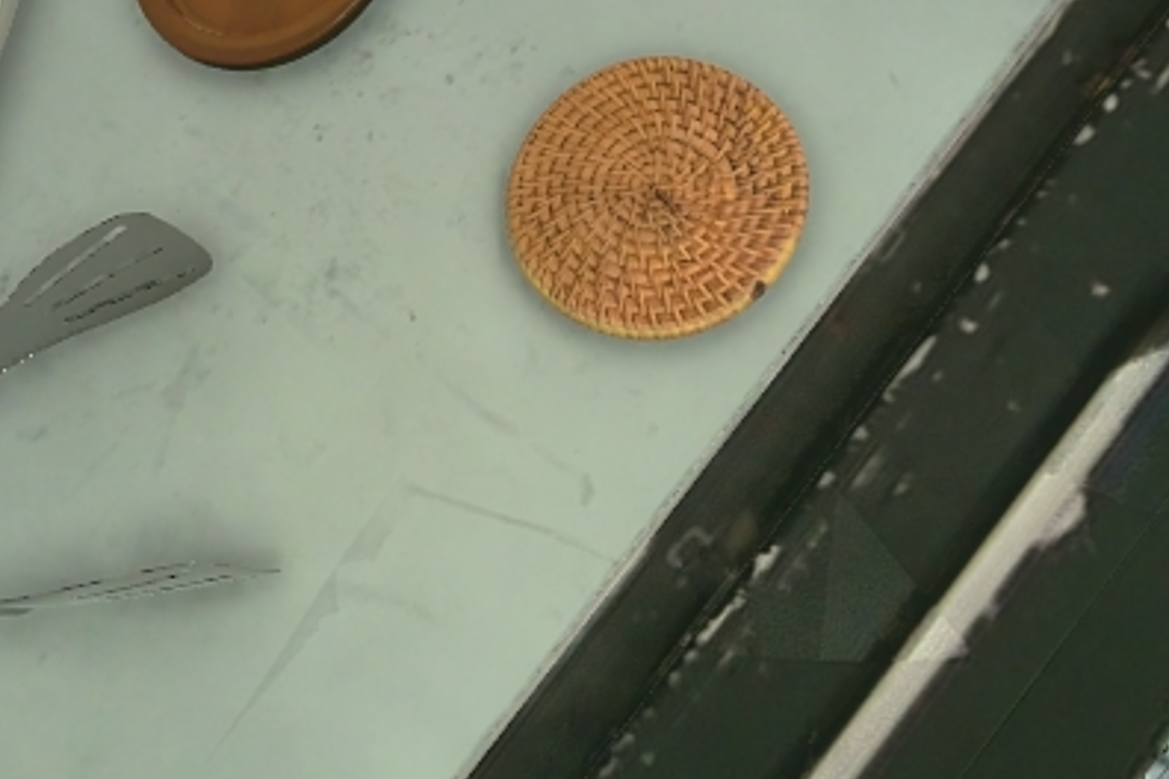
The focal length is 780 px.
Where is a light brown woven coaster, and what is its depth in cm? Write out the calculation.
Location: (718, 187)
Endpoints: (550, 306), (764, 93)
Apparent span = sqrt((764 - 550)^2 + (306 - 93)^2) = 302 px
Real span: about 10.0 cm
Distance from the camera = focal length * real span / apparent span = 780 * 10.0 / 302 = 25.8 cm
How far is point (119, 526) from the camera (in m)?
0.282
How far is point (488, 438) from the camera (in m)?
0.264
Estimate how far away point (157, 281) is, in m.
0.295
